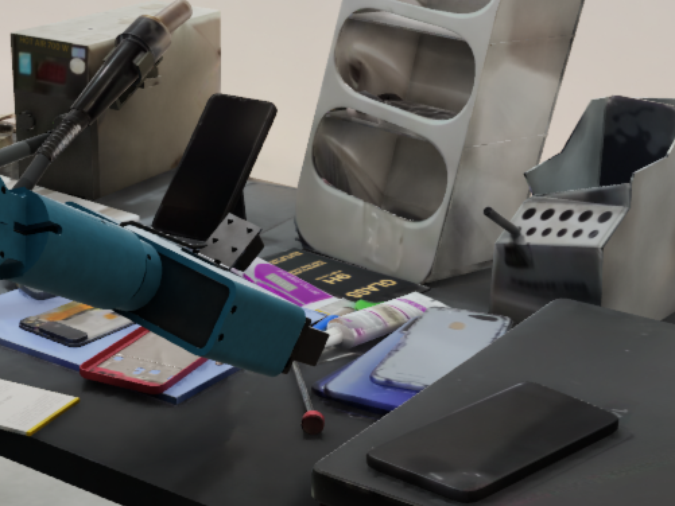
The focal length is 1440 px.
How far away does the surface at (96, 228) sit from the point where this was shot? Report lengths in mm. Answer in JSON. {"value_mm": 769}
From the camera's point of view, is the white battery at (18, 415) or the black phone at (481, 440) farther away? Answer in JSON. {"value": "white battery"}
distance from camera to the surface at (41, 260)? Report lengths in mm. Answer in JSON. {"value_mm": 729}
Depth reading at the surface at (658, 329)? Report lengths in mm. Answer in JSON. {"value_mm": 1055}
